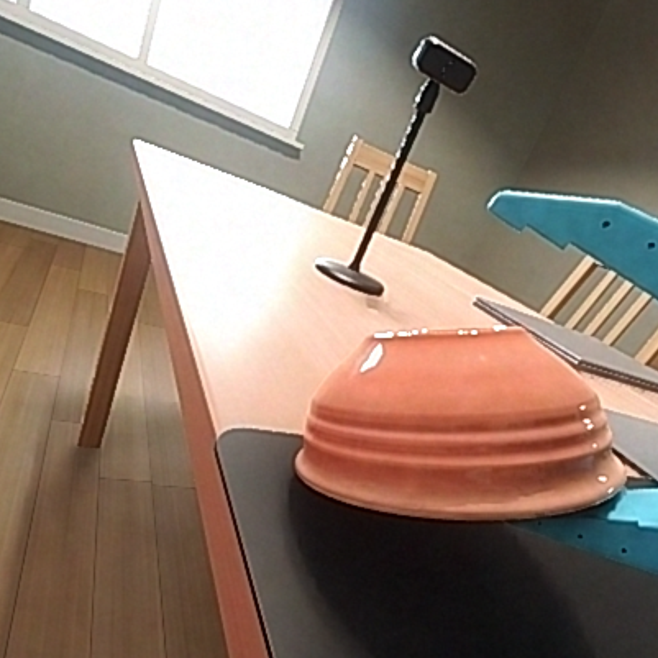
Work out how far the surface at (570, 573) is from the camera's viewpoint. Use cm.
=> It's about 18.0 centimeters away.
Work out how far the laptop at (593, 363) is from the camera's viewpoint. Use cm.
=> It's about 61.0 centimeters away.
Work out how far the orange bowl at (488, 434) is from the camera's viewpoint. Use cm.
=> It's about 11.9 centimeters away.
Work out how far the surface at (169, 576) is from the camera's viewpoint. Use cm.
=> It's about 96.0 centimeters away.
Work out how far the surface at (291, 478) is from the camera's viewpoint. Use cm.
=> It's about 16.5 centimeters away.
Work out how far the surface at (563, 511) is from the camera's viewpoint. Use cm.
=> It's about 11.6 centimeters away.
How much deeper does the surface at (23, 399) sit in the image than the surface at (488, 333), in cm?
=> 114.3 centimeters, approximately.
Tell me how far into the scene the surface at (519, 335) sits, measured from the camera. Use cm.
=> I'd estimate 14.6 centimeters.
